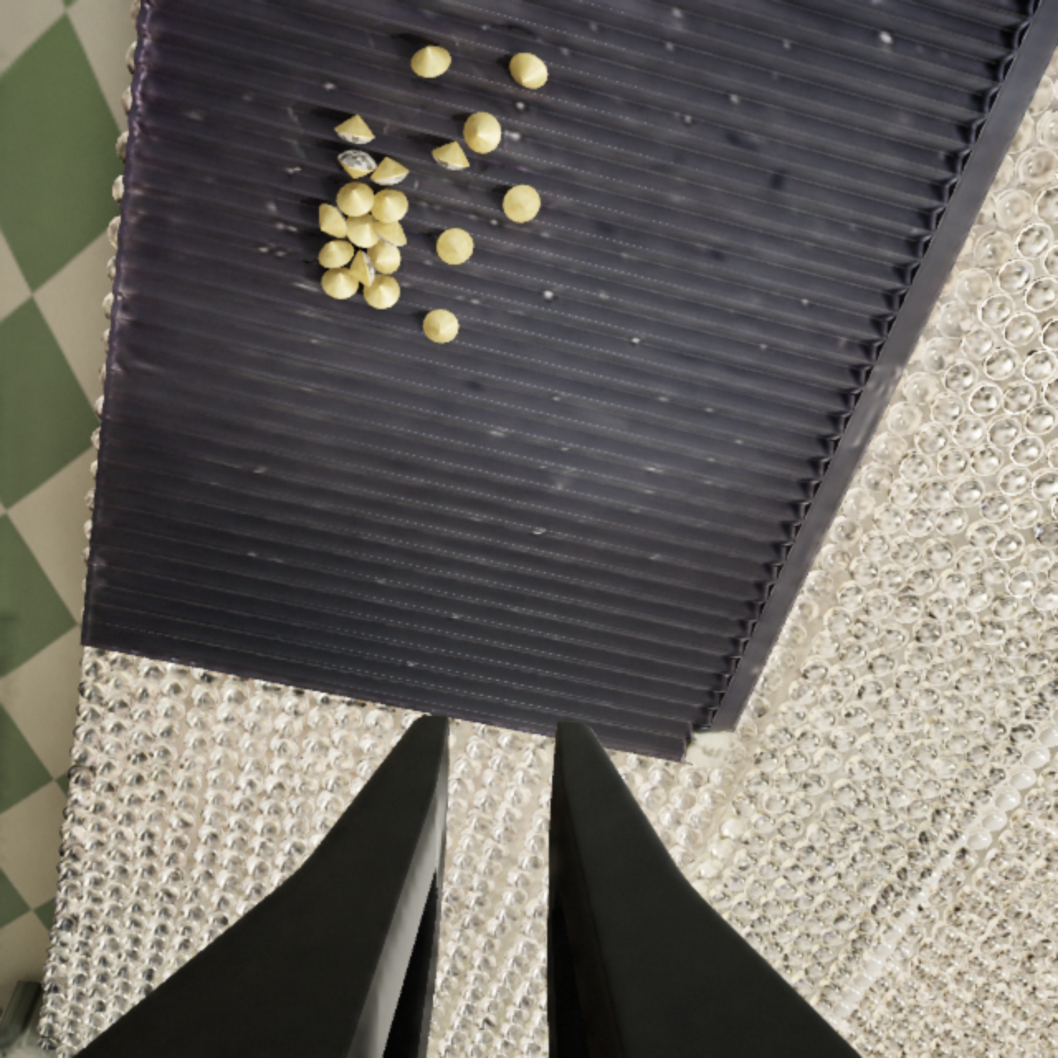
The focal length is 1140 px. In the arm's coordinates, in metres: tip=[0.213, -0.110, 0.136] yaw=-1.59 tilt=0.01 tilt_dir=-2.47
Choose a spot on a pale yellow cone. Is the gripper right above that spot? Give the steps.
Pale yellow cone: pixel (488, 136)
Spot straight below the gripper: (515, 345)
Offset right in the image ≈ -0.007 m
Offset up in the image ≈ 0.037 m
Image right, in the arm's axes = (cos(yaw), sin(yaw)) = (cos(-1.59), sin(-1.59)) = (-0.019, -1.000)
Image up, in the arm's axes = (-sin(yaw), cos(yaw)) = (1.000, -0.019)
Move = offset right * image right + offset up * image up = -0.007 * (-0.019, -1.000) + 0.037 * (1.000, -0.019) = (0.037, 0.006) m
New position = tip + move = (0.213, -0.110) + (0.037, 0.006) = (0.250, -0.104) m
Length of the move = sqrt(0.037^2 + 0.006^2) = 0.037 m
Lined up (within 0.02 m)? 0.037 >= 0.02, so no
